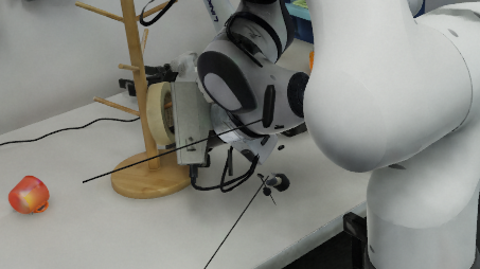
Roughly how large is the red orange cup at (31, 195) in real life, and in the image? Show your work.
True span ≈ 6.5 cm
Edge pixels: (17, 211), (44, 183)
Span in pixels = √((44 - 17)² + (211 - 183)²) = 39 px
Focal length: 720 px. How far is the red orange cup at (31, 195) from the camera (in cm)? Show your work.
Depth = focal length · true span / span in pixels = 720 · 6.5 / 39 = 120.0 cm
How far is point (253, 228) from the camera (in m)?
1.177
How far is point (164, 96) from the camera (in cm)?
126.8
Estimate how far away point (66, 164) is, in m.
1.405
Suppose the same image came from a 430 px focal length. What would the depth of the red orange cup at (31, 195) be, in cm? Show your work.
Depth = focal length · true span / span in pixels = 430 · 6.5 / 39 = 71.7 cm
